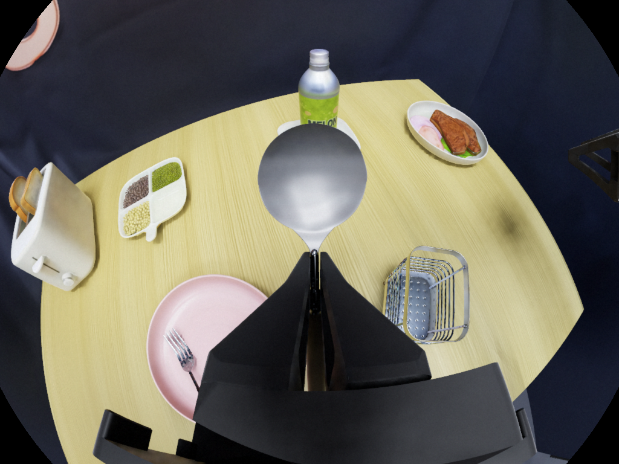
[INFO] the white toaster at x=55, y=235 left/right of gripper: left
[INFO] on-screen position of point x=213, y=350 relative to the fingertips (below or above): below
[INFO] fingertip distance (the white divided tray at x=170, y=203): 0.376 m
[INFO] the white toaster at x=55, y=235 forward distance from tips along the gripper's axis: 0.089 m
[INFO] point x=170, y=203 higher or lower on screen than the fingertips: higher
